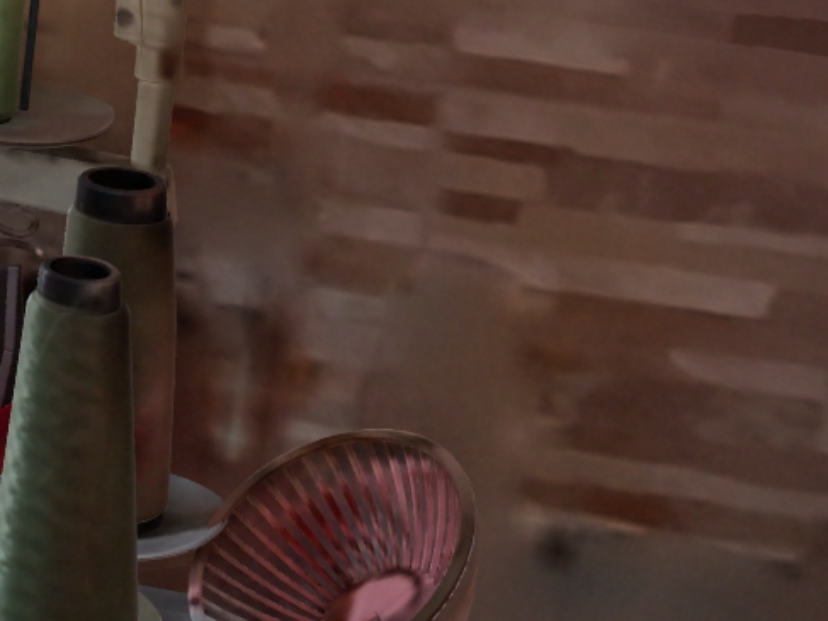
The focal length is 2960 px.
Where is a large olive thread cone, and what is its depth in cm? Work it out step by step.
Pixel: (77, 456)
Endpoints: (7, 438), (133, 438)
Size in the image = 133 - 7 = 126 px
Actual size ~ 5.7 cm
Depth = focal length * actual size / size in the image = 2960 * 5.7 / 126 = 133.9 cm
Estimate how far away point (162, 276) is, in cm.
140.2
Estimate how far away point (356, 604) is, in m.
1.473
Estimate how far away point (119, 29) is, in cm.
147.1
